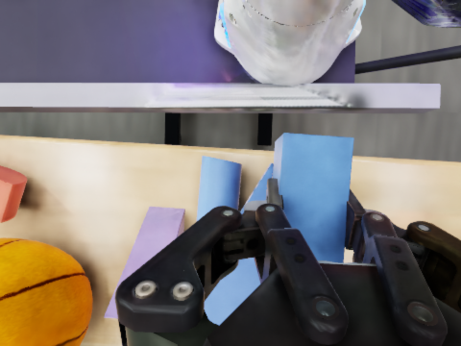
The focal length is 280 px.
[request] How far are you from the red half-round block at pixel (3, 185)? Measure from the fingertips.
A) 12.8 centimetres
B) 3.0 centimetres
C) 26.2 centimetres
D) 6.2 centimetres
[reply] C
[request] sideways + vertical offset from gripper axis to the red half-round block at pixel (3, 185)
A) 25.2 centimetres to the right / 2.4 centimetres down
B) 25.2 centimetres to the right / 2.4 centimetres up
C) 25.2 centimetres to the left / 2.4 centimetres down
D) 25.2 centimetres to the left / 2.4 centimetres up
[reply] C
